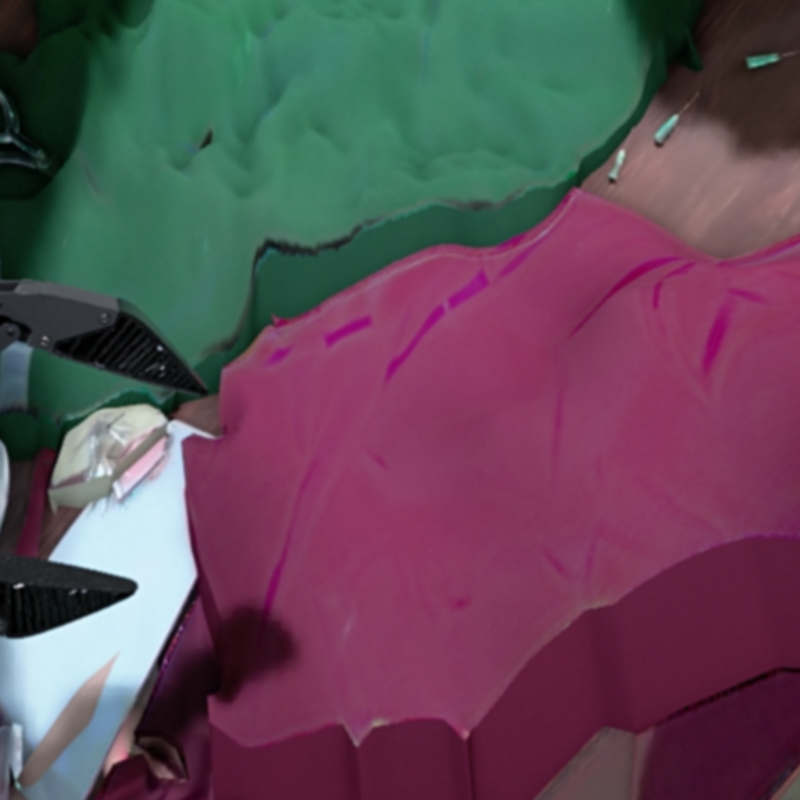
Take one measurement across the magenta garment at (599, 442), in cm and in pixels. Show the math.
True size ≈ 31.2 cm
Edge pixels: (512, 238), (708, 697)
Apparent size = √((708 - 512)² + (697 - 238)²) = 499 px
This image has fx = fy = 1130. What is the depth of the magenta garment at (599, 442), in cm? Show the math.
Distance = focal length · true size / apparent size = 1130 · 31.2 / 499 = 70.7 cm
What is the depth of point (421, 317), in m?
0.730
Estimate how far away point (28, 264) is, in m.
0.818
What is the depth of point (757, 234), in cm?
71.8
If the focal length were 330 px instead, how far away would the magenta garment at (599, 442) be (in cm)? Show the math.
Distance = focal length · true size / apparent size = 330 · 31.2 / 499 = 20.6 cm
